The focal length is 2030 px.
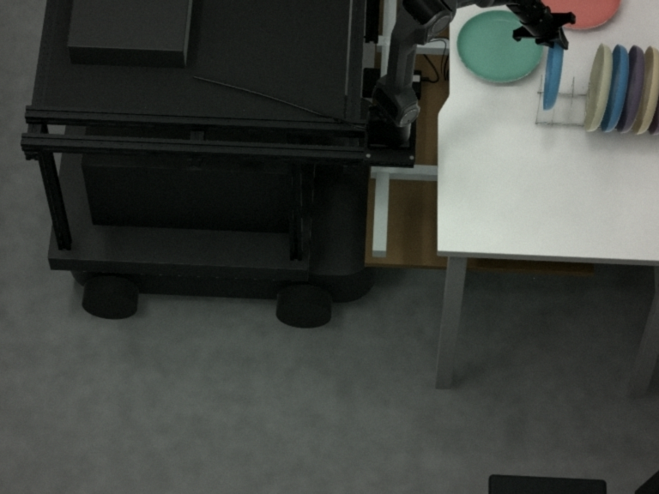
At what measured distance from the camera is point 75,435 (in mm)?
5003

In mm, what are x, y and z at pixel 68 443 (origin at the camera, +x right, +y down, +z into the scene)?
(-645, 486, 4992)

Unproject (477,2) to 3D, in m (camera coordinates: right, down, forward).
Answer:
(0.302, -0.500, 4.140)

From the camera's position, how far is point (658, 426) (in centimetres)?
501.9

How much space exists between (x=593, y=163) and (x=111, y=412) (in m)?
1.380

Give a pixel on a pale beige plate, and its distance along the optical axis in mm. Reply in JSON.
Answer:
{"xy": [601, 72], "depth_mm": 4562}

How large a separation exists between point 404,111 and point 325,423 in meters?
1.077

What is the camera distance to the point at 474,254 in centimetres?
441.0

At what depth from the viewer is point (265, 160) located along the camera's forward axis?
4419mm

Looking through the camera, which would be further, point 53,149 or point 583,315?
point 583,315

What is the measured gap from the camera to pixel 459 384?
507.5 centimetres

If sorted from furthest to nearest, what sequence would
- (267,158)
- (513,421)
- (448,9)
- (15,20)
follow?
(15,20)
(513,421)
(267,158)
(448,9)

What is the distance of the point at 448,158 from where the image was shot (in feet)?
14.834

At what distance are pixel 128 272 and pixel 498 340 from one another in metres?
0.952

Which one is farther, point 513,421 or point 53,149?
point 513,421

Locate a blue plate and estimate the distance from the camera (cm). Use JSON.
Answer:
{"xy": [554, 69], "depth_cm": 434.5}

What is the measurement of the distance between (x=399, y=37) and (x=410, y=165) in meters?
0.416

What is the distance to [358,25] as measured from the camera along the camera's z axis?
461.2cm

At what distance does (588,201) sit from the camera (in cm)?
446.5
